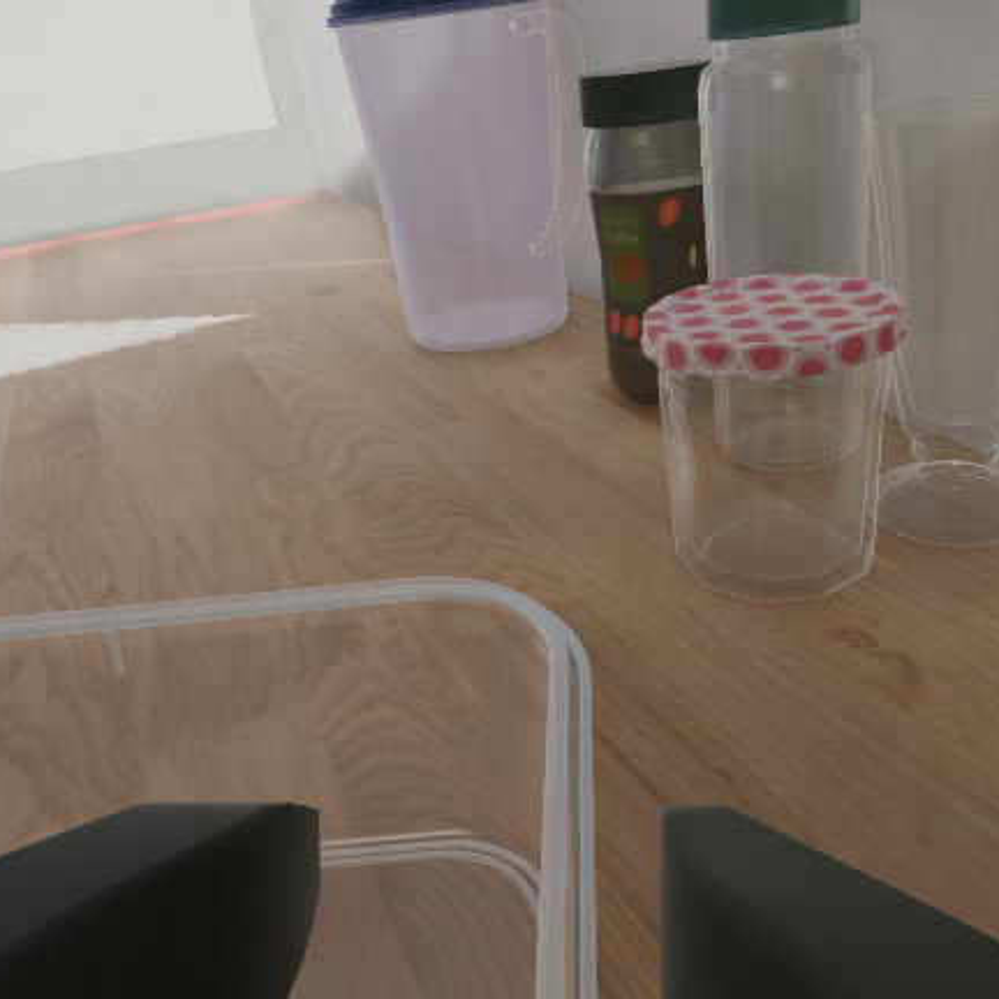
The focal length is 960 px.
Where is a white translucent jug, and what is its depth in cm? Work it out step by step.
Position in the image: (435, 105)
Opposite edges: (453, 9), (501, 346)
Size in pixels = √((501 - 453)² + (346 - 9)²) = 340 px
Actual size ≈ 19.7 cm
Distance from the camera = focal length × actual size / size in pixels = 960 × 19.7 / 340 = 55.6 cm
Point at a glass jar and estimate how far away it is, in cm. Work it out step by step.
Position in the image: (748, 491)
Opposite edges: (669, 485), (878, 475)
Size in pixels = √((878 - 669)² + (485 - 475)²) = 209 px
Actual size ≈ 7.0 cm
Distance from the camera = focal length × actual size / size in pixels = 960 × 7.0 / 209 = 32.2 cm
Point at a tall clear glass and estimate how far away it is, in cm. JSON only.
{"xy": [977, 290], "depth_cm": 31.0}
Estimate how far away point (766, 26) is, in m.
0.344
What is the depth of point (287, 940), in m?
0.087
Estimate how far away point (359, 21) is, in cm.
54.2
